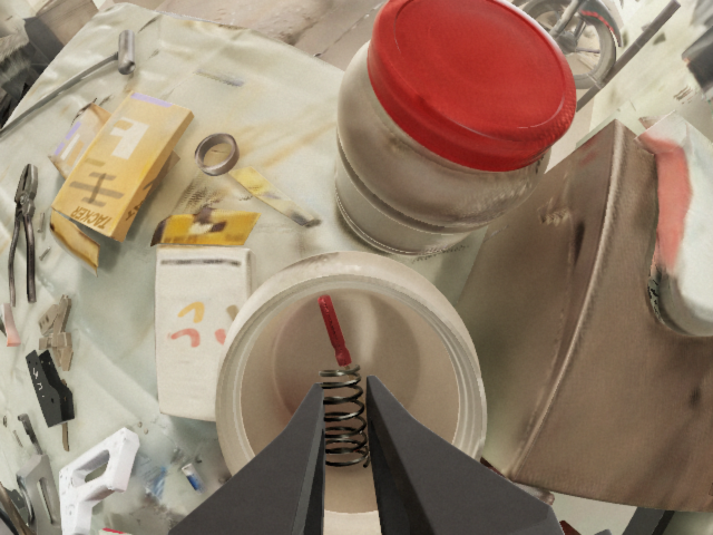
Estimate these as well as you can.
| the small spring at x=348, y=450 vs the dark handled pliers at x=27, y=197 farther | dark handled pliers |
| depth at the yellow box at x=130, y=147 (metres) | 0.295 |
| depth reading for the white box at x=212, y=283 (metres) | 0.296 |
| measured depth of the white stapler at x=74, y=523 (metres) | 0.200 |
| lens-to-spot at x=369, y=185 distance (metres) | 0.205 |
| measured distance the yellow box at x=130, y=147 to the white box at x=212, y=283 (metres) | 0.182 |
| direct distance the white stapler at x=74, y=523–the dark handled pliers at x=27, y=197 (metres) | 0.424 |
